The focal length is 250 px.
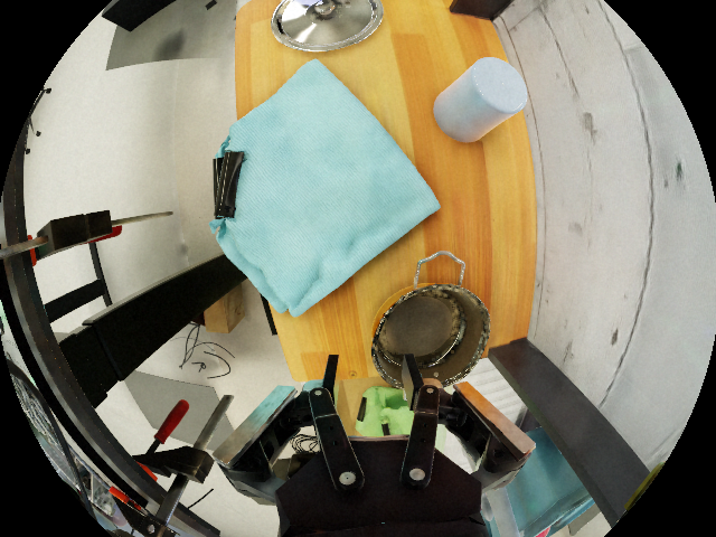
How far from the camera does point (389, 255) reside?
0.194 metres

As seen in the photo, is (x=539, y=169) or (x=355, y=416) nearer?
(x=539, y=169)

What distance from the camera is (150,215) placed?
19.1 centimetres

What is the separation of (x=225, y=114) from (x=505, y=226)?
88.9 cm

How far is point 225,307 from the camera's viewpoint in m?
0.697

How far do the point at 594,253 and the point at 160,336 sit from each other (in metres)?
0.492

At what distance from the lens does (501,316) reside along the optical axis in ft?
0.680

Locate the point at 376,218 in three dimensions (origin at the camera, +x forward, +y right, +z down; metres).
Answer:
(0.176, 0.013, -0.036)

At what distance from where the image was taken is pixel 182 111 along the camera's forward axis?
0.643 meters

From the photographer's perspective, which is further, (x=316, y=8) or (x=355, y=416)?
(x=355, y=416)

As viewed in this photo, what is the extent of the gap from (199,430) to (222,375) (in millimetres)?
621

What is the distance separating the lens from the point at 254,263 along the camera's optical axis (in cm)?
18.5

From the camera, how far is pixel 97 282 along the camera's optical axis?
29.68 inches

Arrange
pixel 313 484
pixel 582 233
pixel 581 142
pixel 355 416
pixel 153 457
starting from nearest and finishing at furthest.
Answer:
pixel 313 484
pixel 581 142
pixel 582 233
pixel 153 457
pixel 355 416

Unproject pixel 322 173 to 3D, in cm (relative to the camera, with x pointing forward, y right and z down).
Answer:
(16.7, -2.5, -6.7)

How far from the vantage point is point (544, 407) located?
0.128 m

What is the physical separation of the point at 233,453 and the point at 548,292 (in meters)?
0.250
